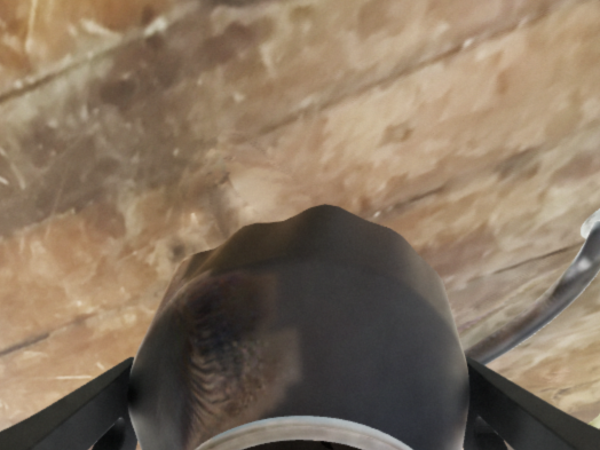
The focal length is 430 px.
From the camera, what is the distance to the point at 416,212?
0.153m

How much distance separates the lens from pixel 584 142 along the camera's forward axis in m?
0.144

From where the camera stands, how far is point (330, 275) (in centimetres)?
8.3

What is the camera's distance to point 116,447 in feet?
0.313

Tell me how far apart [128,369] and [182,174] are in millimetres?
69

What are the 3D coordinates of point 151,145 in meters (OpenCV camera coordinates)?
(-0.049, -0.026, 0.142)

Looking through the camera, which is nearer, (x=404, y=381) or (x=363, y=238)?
(x=404, y=381)

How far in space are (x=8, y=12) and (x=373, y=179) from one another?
12.2cm

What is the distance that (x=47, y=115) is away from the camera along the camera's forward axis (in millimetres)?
138

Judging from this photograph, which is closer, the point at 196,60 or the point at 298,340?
the point at 298,340

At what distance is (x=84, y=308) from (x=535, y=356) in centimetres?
18.5

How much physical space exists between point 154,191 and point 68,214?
0.032 meters

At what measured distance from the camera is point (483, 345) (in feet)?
0.502

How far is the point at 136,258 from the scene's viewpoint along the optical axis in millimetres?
158

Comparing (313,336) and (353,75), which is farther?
(353,75)

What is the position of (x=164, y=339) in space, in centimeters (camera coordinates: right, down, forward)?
(-2.7, 2.3, 8.6)

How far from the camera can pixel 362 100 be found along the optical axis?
137 mm

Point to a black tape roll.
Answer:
(330,291)
